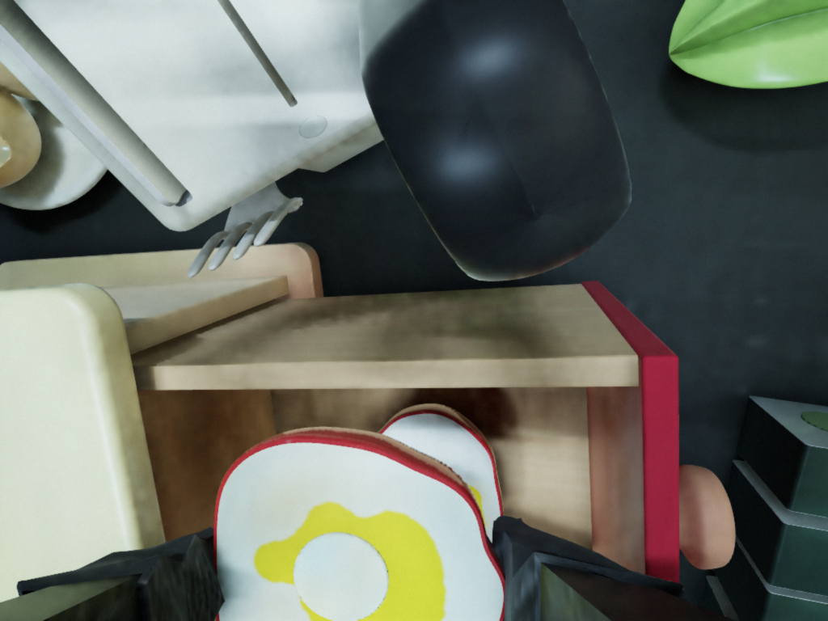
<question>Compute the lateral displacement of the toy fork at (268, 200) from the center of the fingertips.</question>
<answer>2.2 cm to the left</answer>
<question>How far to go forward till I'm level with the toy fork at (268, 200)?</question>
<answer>1.0 cm</answer>
